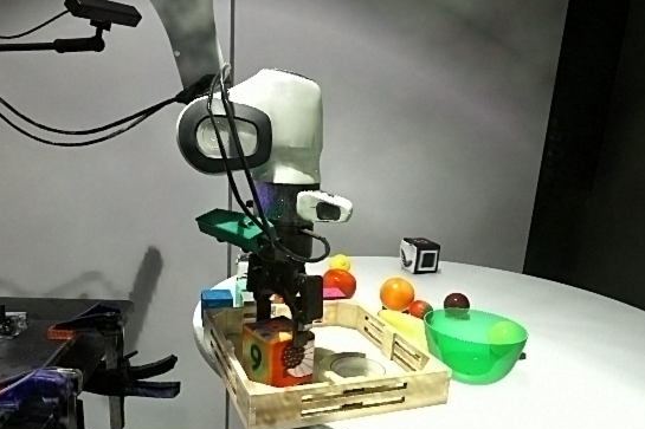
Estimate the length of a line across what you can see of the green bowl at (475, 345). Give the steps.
True size: about 13.3 cm
Edges: (427, 346), (524, 346)
Size in pixels = 524 - 427 = 97 px
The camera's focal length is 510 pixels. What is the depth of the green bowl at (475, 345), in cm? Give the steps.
Depth = focal length * true size / size in pixels = 510 * 13.3 / 97 = 69.9 cm
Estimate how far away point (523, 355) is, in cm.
88.0
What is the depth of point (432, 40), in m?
1.493
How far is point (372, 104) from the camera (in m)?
1.528
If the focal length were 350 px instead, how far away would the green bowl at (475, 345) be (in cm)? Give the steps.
Depth = focal length * true size / size in pixels = 350 * 13.3 / 97 = 48.0 cm
